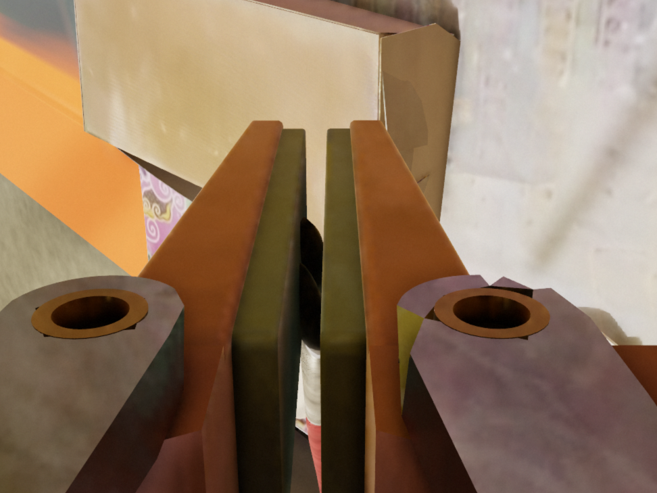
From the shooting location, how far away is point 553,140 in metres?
0.316

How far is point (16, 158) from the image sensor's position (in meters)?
1.218

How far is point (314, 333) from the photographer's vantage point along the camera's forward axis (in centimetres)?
8.6

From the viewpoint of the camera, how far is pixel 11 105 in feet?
3.858

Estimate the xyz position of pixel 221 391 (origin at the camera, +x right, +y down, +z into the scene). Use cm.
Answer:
(-0.6, 0.9, 4.9)

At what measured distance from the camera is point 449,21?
335mm

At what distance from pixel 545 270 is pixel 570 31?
0.311 feet

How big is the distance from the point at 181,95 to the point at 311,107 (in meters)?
0.091

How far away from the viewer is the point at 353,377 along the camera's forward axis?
2.14 inches

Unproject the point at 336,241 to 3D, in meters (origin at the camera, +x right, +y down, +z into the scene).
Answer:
(0.001, 0.000, 0.070)

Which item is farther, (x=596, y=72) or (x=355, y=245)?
(x=596, y=72)

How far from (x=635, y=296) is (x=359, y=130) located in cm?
23.7

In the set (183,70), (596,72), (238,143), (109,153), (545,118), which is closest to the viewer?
(238,143)

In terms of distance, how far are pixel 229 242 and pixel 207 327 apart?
0.015 m

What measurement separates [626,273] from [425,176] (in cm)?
9.0

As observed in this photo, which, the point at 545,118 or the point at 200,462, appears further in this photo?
the point at 545,118

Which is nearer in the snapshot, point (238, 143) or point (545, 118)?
point (238, 143)

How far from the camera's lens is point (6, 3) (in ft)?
3.579

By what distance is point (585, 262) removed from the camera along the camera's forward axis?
0.321m

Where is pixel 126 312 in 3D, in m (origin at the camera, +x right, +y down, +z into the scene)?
(-0.011, 0.004, 0.045)

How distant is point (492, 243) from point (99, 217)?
2.657 feet

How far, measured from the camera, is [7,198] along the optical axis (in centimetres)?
129.5

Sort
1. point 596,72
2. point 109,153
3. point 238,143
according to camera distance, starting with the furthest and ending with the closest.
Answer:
point 109,153, point 596,72, point 238,143
